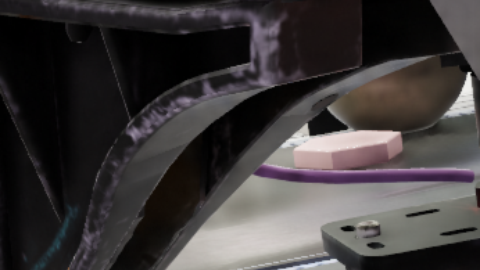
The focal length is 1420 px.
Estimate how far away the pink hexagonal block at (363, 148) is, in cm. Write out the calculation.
True span ≈ 7.1 cm
Edges: (294, 159), (402, 142)
Span in the image = √((402 - 294)² + (159 - 142)²) = 109 px
Distance from the camera = focal length · true span / span in the image = 1420 · 7.1 / 109 = 92.5 cm
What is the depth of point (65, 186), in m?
0.274
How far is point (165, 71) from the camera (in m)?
0.234
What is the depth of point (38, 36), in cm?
26.5
